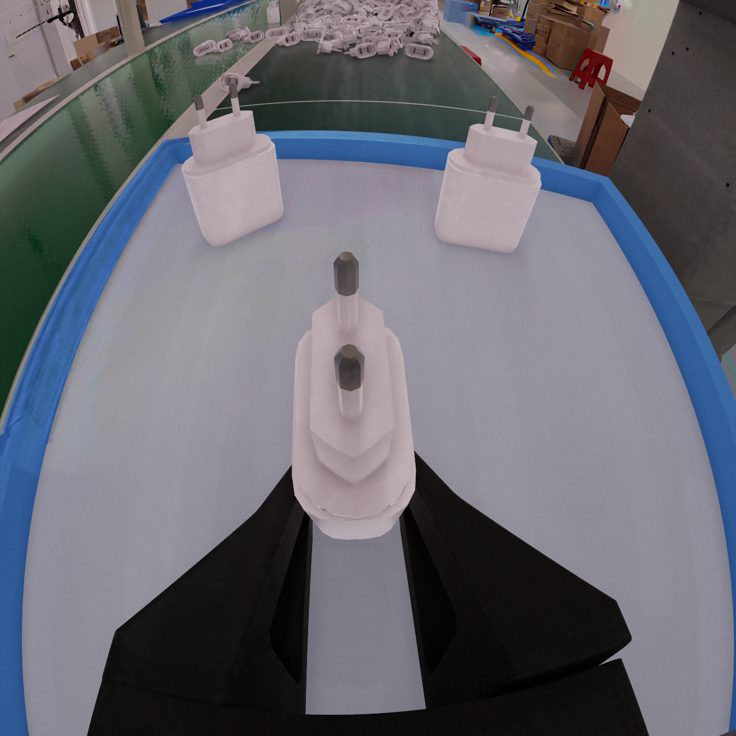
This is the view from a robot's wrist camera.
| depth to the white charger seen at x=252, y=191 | 7.1 in. |
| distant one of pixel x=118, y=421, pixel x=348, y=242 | Pixel x=348, y=242. |
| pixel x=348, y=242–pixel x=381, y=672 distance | 7.7 in. |
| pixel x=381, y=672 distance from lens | 3.9 in. |
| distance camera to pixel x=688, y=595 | 4.1 in. |
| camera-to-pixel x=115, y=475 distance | 5.0 in. |
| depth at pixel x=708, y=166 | 8.3 in. |
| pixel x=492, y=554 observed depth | 2.1 in. |
